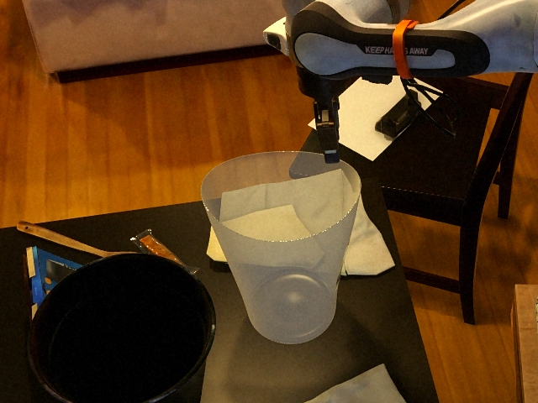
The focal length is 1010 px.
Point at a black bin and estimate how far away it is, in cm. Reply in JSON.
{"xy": [127, 317], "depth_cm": 166.2}
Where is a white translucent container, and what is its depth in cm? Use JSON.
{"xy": [290, 295], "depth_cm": 165.0}
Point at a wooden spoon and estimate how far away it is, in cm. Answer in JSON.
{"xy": [65, 241], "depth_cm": 195.8}
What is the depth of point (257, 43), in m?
3.35
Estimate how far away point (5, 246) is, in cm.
196.8
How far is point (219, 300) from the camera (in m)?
1.85
